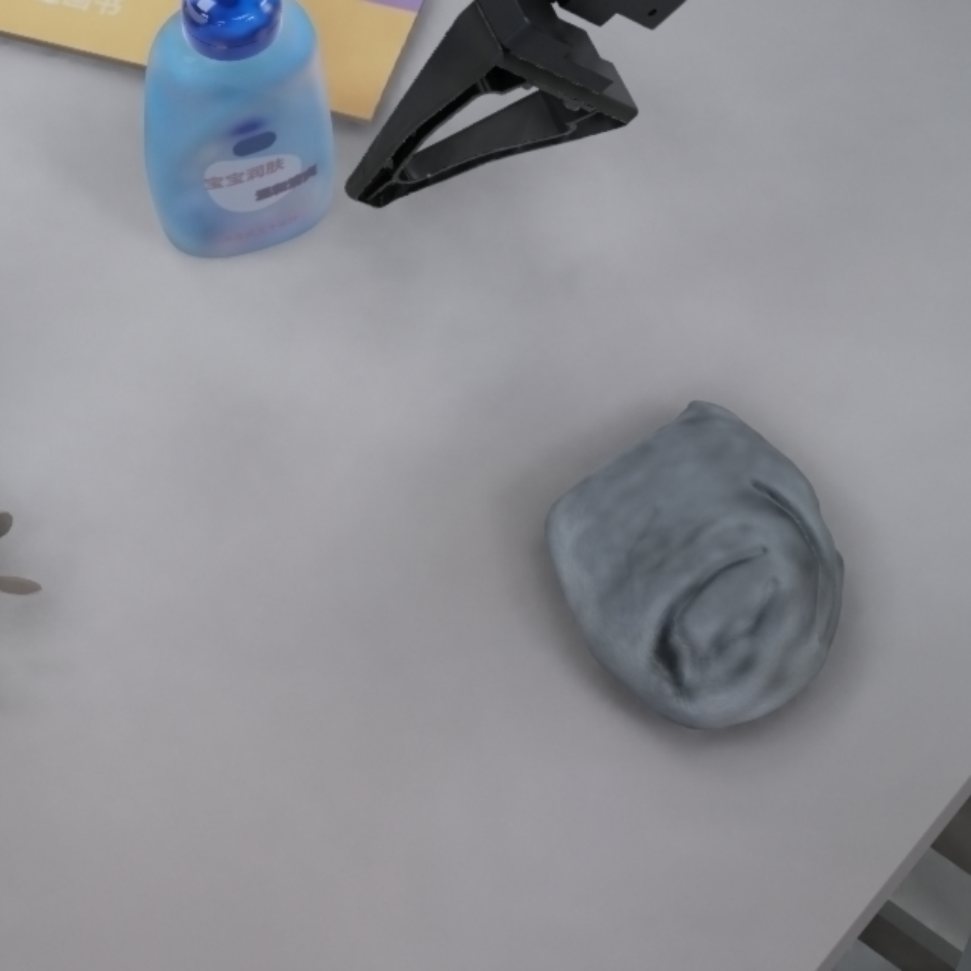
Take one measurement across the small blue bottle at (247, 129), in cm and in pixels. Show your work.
Actual span ≈ 5.4 cm
Edge pixels: (144, 138), (332, 122)
Span in the image = √((332 - 144)² + (138 - 122)²) = 189 px
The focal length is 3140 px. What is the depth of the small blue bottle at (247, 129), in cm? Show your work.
Distance = focal length × actual span / span in the image = 3140 × 5.4 / 189 = 89.7 cm
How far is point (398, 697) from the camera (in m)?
0.857
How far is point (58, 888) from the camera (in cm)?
83.0
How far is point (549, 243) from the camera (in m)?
0.930
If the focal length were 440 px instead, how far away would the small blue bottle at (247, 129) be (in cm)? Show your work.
Distance = focal length × actual span / span in the image = 440 × 5.4 / 189 = 12.6 cm
